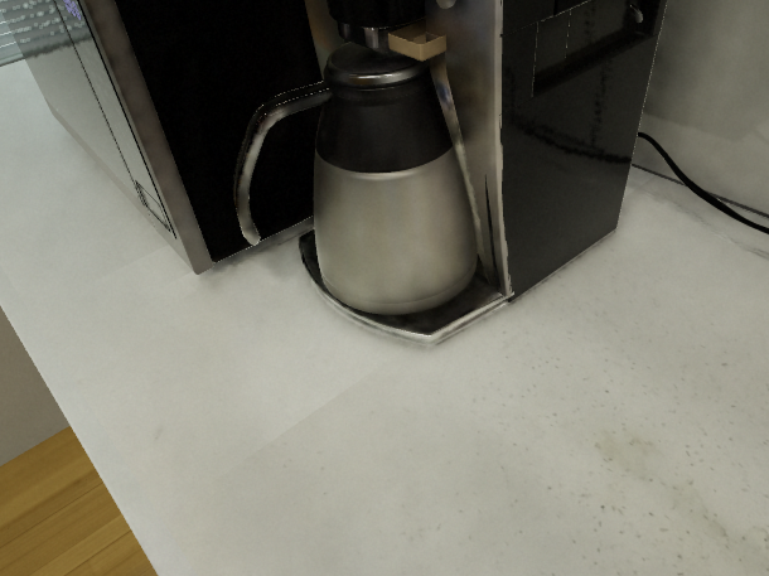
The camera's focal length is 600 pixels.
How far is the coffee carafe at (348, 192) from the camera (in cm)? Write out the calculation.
Real span ~ 19.4 cm
Opposite edges: (316, 82), (384, 314)
Span in the image = sqrt((384 - 316)**2 + (314 - 82)**2) = 242 px
Depth = focal length * real span / span in the image = 600 * 19.4 / 242 = 48.1 cm
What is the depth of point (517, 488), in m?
0.419
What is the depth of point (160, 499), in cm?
43.8
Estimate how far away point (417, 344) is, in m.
0.524
